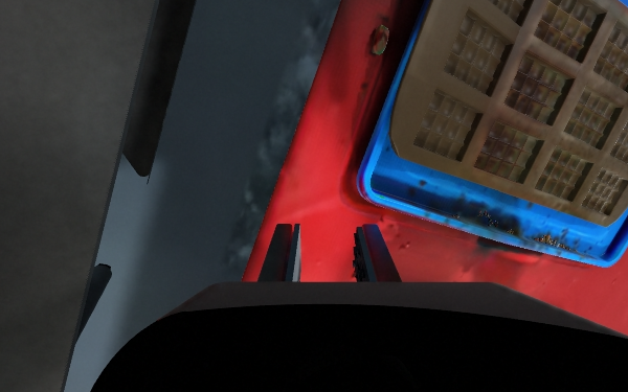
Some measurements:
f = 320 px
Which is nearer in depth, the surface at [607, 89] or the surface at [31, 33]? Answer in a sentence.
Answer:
Of the surface at [607, 89] and the surface at [31, 33], the camera is closer to the surface at [31, 33].
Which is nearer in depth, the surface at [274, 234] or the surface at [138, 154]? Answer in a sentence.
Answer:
Of the surface at [274, 234] and the surface at [138, 154], the camera is closer to the surface at [274, 234].
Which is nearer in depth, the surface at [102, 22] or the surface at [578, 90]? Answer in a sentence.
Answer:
Of the surface at [102, 22] and the surface at [578, 90], the camera is closer to the surface at [102, 22].
